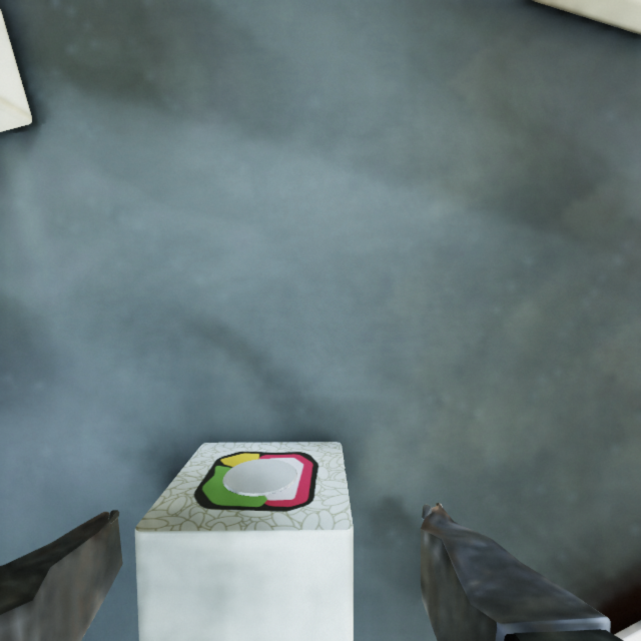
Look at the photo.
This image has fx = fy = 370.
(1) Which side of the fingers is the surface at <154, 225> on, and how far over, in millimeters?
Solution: Taken left-right from the claw, the surface at <154, 225> is located 32 mm to the left.
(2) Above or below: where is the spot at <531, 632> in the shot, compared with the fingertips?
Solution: The spot at <531, 632> appears below the fingertips in the shot.
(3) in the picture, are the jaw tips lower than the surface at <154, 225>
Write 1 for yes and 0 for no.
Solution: 1.
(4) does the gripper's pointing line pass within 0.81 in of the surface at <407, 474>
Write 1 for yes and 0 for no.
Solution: 0
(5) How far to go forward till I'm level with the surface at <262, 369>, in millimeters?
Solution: In the pointing direction, the distance still to close between the jaws and the surface at <262, 369> is 27 mm.
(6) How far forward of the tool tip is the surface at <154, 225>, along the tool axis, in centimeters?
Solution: The along-axis distance from the fingertips to the surface at <154, 225> works out to 3.7 cm.
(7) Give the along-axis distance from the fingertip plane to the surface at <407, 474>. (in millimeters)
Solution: In the gripper's forward direction, the gap from the tips to the surface at <407, 474> measures 20 mm.
